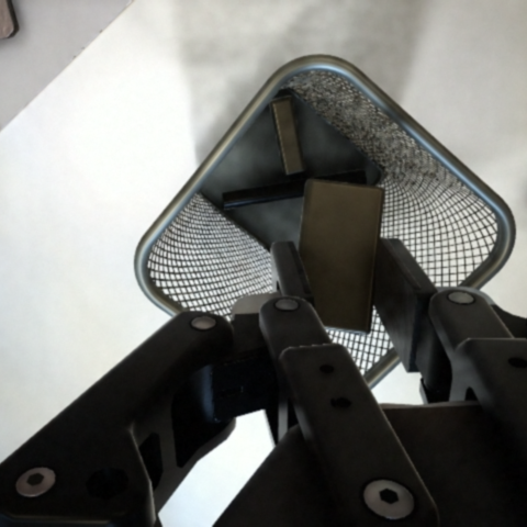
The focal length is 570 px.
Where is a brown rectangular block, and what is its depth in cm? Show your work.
Location: (288, 121)
Edge pixels: (280, 97), (295, 173)
Size in the image = sqrt((295 - 280)^2 + (173 - 97)^2) = 77 px
True size ≈ 3.6 cm
Depth = focal length * true size / size in the image = 570 * 3.6 / 77 = 26.6 cm
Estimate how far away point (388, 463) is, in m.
0.07
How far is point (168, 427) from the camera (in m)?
0.10
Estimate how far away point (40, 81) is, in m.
0.41
